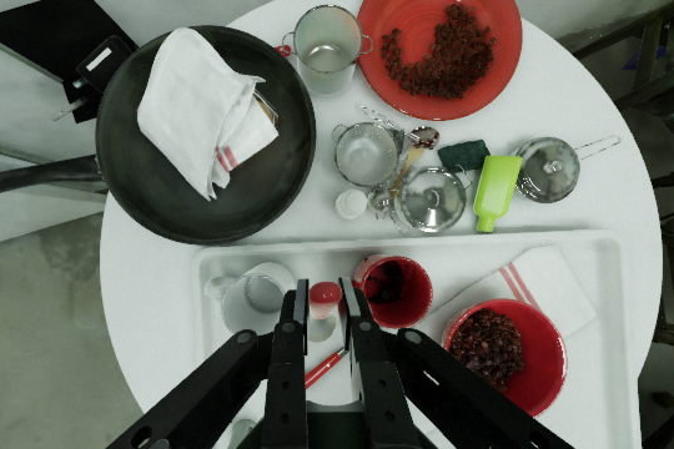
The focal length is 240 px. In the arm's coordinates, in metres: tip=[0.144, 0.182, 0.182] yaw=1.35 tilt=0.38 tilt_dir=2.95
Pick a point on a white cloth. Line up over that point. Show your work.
White cloth: pixel (217, 117)
Where the gripper would land: (317, 252)
Offset right in the image ≈ -0.122 m
Offset up in the image ≈ 0.171 m
Image right, in the arm's axes = (cos(yaw), sin(yaw)) = (cos(1.35), sin(1.35)) = (0.219, 0.976)
Image up, in the arm's axes = (-sin(yaw), cos(yaw)) = (-0.976, 0.219)
Move = offset right × image right + offset up × image up = -0.122 × (0.219, 0.976) + 0.171 × (-0.976, 0.219) = (-0.194, -0.082) m
Goal = tip + move = (0.144, 0.182) + (-0.194, -0.082) = (-0.050, 0.100) m
Length of the move = √((-0.194)² + (-0.082)²) = 0.211 m
Lined up to begin with (within 0.02 m)? 0.211 ≥ 0.02, so no
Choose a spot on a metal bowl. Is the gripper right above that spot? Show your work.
Metal bowl: pixel (372, 154)
Where the gripper would land: (317, 252)
Offset right in the image ≈ 0.087 m
Offset up in the image ≈ 0.158 m
Image right, in the arm's axes = (cos(yaw), sin(yaw)) = (cos(1.35), sin(1.35)) = (0.219, 0.976)
Image up, in the arm's axes = (-sin(yaw), cos(yaw)) = (-0.976, 0.219)
Move = offset right × image right + offset up × image up = 0.087 × (0.219, 0.976) + 0.158 × (-0.976, 0.219) = (-0.135, 0.120) m
Goal = tip + move = (0.144, 0.182) + (-0.135, 0.120) = (0.009, 0.302) m
Length of the move = √((-0.135)² + 0.120²) = 0.181 m
Lined up (within 0.02 m)? 0.181 ≥ 0.02, so no
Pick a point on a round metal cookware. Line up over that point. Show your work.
Round metal cookware: pixel (549, 167)
Where the gripper would land: (317, 252)
Offset right in the image ≈ 0.340 m
Offset up in the image ≈ 0.129 m
Image right, in the arm's axes = (cos(yaw), sin(yaw)) = (cos(1.35), sin(1.35)) = (0.219, 0.976)
Image up, in the arm's axes = (-sin(yaw), cos(yaw)) = (-0.976, 0.219)
Move = offset right × image right + offset up × image up = 0.340 × (0.219, 0.976) + 0.129 × (-0.976, 0.219) = (-0.051, 0.360) m
Goal = tip + move = (0.144, 0.182) + (-0.051, 0.360) = (0.093, 0.542) m
Length of the move = √((-0.051)² + 0.360²) = 0.364 m
Lined up to begin with (within 0.02 m)? 0.364 ≥ 0.02, so no
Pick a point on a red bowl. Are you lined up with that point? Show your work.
Red bowl: pixel (539, 366)
Where the gripper would land: (317, 252)
Offset right in the image ≈ 0.313 m
Offset up in the image ≈ -0.155 m
Image right, in the arm's axes = (cos(yaw), sin(yaw)) = (cos(1.35), sin(1.35)) = (0.219, 0.976)
Image up, in the arm's axes = (-sin(yaw), cos(yaw)) = (-0.976, 0.219)
Move = offset right × image right + offset up × image up = 0.313 × (0.219, 0.976) + (-0.155) × (-0.976, 0.219) = (0.220, 0.272) m
Goal = tip + move = (0.144, 0.182) + (0.220, 0.272) = (0.364, 0.454) m
Length of the move = √(0.220² + 0.272²) = 0.350 m
Lined up (within 0.02 m)? 0.350 ≥ 0.02, so no
